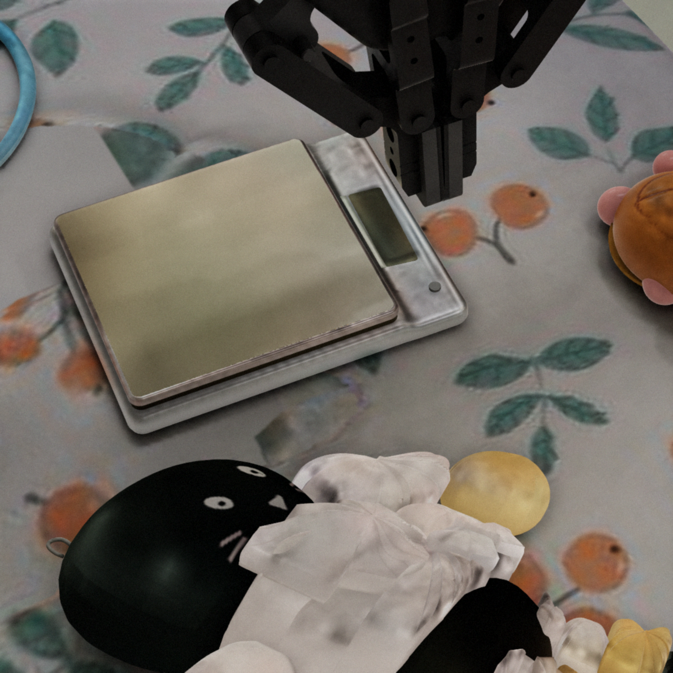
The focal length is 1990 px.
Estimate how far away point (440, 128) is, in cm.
65.3
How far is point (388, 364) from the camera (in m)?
0.701
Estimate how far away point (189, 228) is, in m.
0.728
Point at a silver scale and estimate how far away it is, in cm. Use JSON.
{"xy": [310, 296], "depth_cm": 70.2}
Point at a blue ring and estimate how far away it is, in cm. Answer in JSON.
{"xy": [20, 56], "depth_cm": 81.5}
